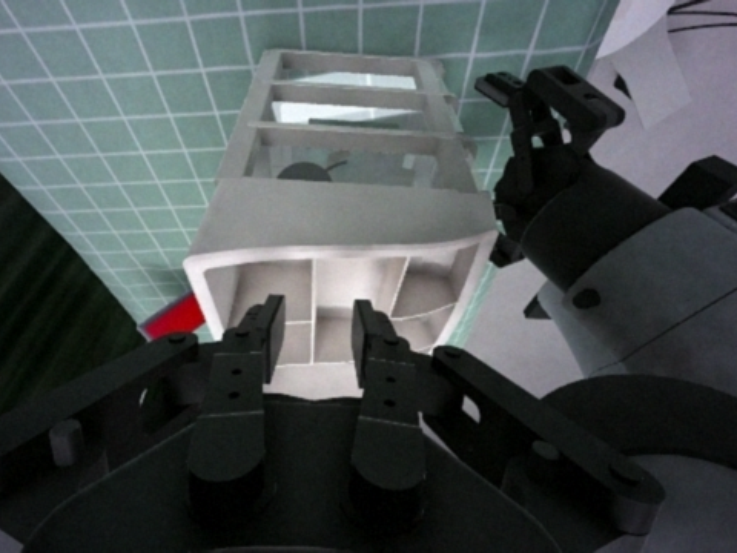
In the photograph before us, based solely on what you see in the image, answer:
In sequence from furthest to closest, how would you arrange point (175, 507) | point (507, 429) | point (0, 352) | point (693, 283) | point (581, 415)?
1. point (0, 352)
2. point (693, 283)
3. point (581, 415)
4. point (507, 429)
5. point (175, 507)

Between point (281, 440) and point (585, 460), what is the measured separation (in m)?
0.061

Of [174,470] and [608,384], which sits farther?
[608,384]

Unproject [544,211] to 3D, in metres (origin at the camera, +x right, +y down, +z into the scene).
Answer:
(0.111, -0.042, 0.243)

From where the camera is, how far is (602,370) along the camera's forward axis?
0.472 m

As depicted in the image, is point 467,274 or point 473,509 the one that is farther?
point 467,274

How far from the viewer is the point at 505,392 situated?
96 mm

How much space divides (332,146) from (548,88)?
5.57 inches

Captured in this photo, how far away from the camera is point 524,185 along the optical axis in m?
0.267

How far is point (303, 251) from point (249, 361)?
0.264ft

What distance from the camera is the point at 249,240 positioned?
0.156m

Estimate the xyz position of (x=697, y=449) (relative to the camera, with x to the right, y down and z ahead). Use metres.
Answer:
(0.092, 0.049, 0.112)

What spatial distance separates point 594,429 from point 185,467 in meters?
0.127

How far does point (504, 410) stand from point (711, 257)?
0.175 metres

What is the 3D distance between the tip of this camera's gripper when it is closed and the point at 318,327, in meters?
0.125

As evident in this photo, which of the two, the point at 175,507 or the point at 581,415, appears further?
the point at 581,415

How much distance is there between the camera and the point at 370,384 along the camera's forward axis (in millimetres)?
82

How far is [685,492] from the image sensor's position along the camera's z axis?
0.353ft

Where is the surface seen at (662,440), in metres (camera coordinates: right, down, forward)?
(0.086, 0.049, 0.116)

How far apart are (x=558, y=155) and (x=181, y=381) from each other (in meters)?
0.257

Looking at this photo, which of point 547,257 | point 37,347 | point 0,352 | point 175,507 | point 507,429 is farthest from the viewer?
point 37,347

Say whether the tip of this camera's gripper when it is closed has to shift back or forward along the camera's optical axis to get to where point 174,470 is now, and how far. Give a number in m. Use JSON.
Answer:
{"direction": "back", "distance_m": 0.092}

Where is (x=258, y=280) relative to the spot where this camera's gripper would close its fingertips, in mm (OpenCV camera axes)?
(-50, -18, 71)

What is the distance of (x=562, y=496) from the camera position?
76 mm

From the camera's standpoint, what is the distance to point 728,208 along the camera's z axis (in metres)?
0.238

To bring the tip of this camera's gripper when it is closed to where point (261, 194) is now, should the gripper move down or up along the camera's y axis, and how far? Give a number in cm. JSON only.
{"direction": "up", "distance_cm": 6.2}

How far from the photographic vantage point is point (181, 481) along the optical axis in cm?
5.8
